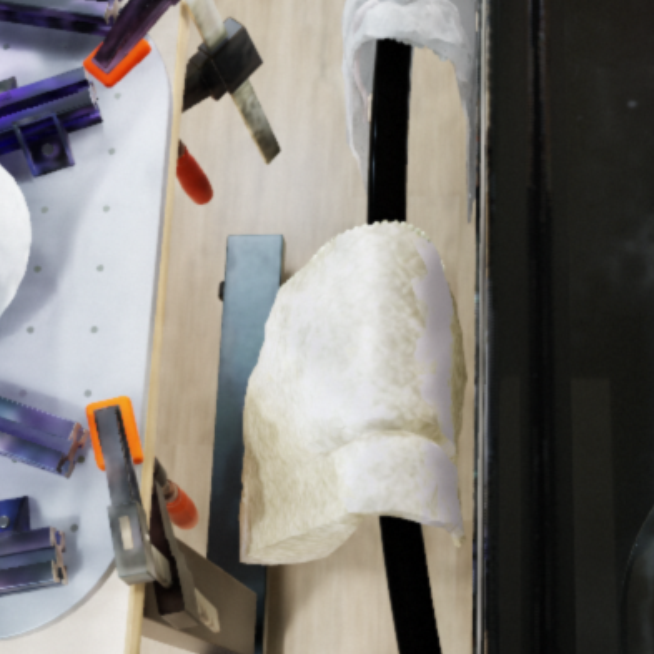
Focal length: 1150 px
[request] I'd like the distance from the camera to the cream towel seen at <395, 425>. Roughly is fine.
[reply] 23 in, roughly.
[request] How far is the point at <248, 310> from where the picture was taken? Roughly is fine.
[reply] Maybe 57 in.
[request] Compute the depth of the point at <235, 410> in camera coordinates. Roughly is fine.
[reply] 56 in or so.
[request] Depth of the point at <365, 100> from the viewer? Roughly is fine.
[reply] That's 29 in.
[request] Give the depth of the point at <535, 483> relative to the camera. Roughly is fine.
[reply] It's roughly 20 in from the lens.
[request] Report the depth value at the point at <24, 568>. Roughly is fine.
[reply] Depth: 24 in.
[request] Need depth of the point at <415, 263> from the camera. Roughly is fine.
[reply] About 24 in.
